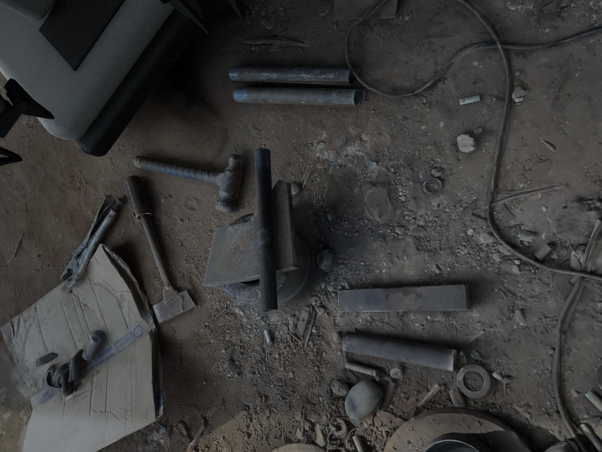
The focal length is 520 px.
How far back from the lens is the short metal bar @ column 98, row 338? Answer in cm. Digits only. 114.1
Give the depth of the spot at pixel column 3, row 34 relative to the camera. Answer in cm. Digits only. 111.2
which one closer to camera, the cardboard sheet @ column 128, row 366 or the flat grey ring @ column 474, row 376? flat grey ring
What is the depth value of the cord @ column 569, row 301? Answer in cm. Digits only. 77.2
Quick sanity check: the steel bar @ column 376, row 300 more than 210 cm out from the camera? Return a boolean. False
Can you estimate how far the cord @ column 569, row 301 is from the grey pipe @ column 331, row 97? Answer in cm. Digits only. 52.4
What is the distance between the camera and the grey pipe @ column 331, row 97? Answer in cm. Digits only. 96.1
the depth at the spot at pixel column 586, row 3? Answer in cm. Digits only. 83.8
